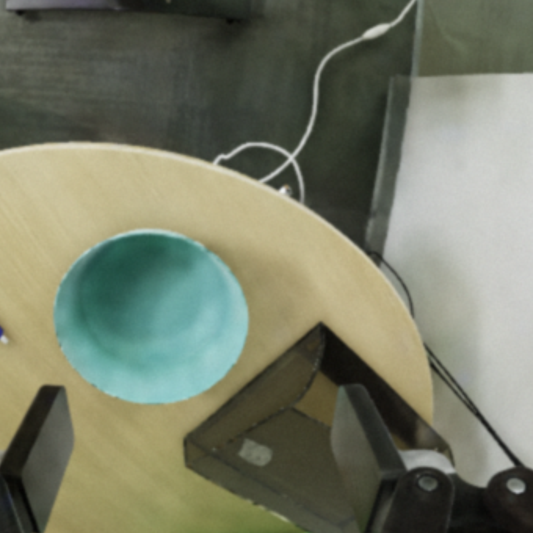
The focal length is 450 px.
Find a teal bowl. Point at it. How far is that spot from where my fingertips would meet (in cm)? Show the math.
Where the fingertips would meet: at (202, 399), depth ≈ 12.3 cm
Teal bowl: at (113, 326), depth ≈ 43.9 cm
Forward = object depth - fingertip depth = 43.9 - 12.3 = 31.6 cm
Right of the fingertips ≈ -9.0 cm
Down from the fingertips ≈ 5.9 cm
Distance = √(forward² + right² + down²) = √(31.6² + (-9.0)² + 5.9²) = 33.4 cm
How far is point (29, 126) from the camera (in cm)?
110.2
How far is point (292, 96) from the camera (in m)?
1.129
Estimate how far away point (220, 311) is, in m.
0.434
